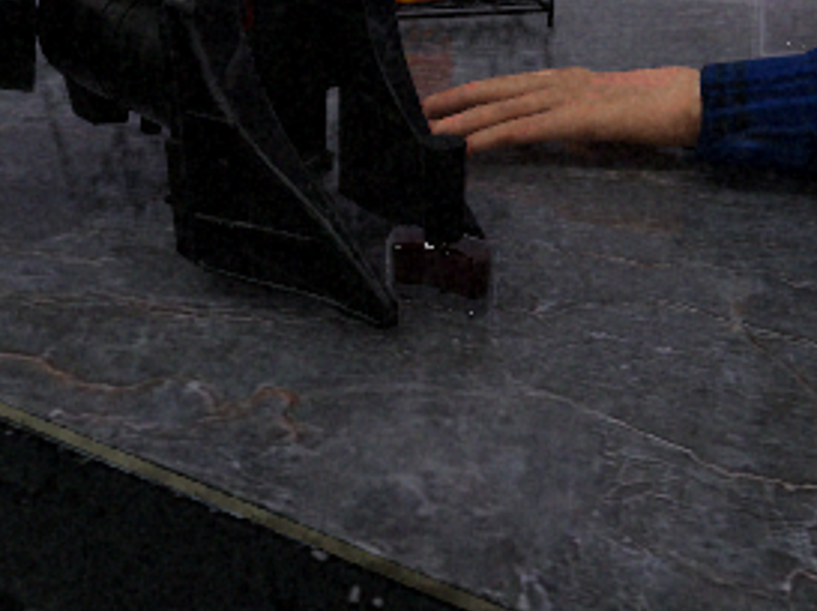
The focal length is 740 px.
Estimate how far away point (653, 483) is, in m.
0.20
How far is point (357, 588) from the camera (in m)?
0.17
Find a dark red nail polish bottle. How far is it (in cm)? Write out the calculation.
Pixel: (462, 265)
Edges: (386, 266), (496, 280)
Apparent size = √((496 − 386)² + (280 − 266)²) = 111 px
True size ≈ 4.0 cm
Depth = focal length × true size / apparent size = 740 × 4.0 / 111 = 26.7 cm
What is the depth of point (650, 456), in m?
0.21
